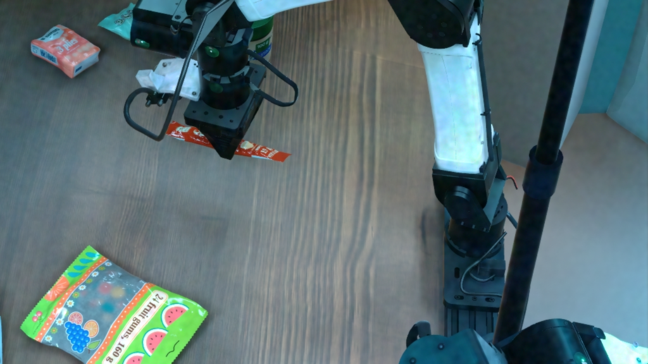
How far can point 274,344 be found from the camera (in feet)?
6.888

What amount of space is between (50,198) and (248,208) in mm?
237

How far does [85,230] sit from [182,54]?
0.273 meters

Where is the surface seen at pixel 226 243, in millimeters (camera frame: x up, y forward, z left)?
(-73, 2188, 115)

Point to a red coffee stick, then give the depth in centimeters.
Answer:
(262, 151), 216.2 centimeters

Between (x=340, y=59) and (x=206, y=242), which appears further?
(x=340, y=59)

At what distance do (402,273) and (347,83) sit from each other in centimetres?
31.0

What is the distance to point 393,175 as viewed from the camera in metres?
2.274

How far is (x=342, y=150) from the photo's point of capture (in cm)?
229.4

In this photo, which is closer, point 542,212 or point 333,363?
point 542,212

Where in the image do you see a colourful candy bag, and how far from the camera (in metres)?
(93,286), 2.092 metres

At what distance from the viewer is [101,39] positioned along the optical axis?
2.388m

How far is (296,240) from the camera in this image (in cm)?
219.8

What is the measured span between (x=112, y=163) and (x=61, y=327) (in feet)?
0.851

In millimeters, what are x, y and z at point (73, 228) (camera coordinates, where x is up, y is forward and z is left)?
(-55, 2187, 297)

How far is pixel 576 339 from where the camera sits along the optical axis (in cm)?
146.8

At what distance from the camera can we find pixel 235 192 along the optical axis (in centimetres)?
223.9

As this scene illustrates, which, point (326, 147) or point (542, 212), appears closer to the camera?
point (542, 212)

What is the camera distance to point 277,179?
7.406ft
